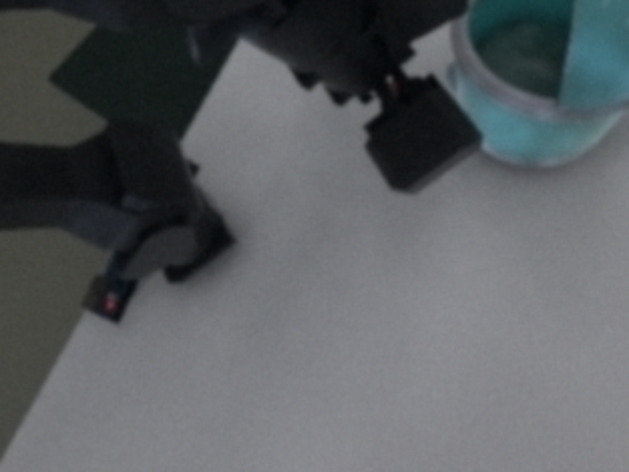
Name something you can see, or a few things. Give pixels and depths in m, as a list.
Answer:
- turquoise bin [575,35]: 0.254 m

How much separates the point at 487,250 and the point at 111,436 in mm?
344

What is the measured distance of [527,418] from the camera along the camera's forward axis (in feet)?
1.27

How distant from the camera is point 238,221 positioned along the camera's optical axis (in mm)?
457

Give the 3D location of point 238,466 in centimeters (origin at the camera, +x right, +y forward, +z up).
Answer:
(-5.8, 41.8, -16.0)

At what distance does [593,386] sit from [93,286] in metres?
0.41

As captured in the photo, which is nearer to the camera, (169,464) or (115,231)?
(115,231)

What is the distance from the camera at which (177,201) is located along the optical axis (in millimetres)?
301

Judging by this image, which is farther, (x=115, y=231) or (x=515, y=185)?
(x=515, y=185)

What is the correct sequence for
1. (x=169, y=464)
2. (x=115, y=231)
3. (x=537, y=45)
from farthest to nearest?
(x=169, y=464)
(x=537, y=45)
(x=115, y=231)

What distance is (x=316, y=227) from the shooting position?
442 millimetres

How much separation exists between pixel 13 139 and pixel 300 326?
4.713 feet

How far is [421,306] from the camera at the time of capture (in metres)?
0.41

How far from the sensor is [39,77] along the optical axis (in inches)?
58.31

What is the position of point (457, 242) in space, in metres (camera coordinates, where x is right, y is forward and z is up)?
(0.122, 0.418, 0.005)

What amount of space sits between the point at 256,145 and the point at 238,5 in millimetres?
311

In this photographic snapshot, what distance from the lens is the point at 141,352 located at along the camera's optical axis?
17.66 inches

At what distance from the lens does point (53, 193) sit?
26.2 cm
